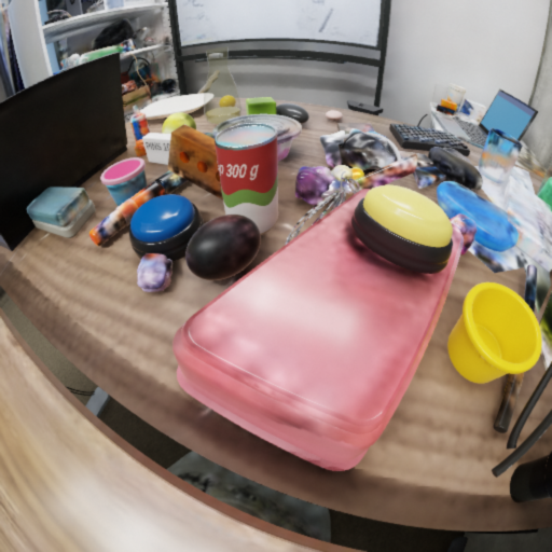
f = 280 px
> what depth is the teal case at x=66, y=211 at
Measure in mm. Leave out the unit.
290
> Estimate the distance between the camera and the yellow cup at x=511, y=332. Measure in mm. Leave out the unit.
186
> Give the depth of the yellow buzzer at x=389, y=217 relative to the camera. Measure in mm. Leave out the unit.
176
